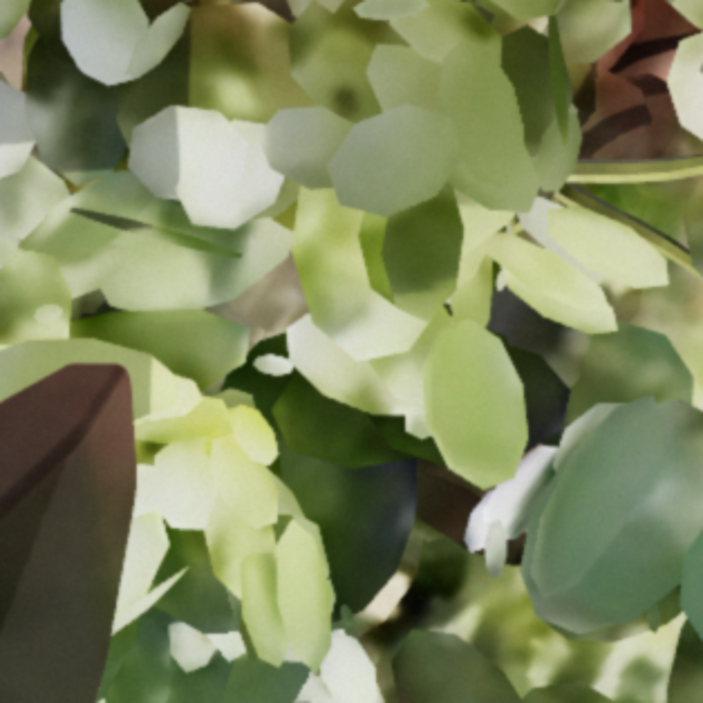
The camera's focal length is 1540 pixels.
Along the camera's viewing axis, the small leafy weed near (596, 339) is 18.3 centimeters out.
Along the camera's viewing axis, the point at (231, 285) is 14.1 centimeters out.
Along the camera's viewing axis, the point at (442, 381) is 11.8 centimeters out.
